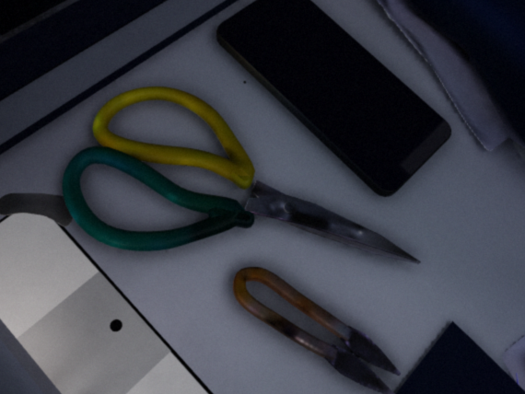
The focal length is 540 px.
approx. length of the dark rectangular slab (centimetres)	16.0
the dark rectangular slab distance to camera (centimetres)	35.6
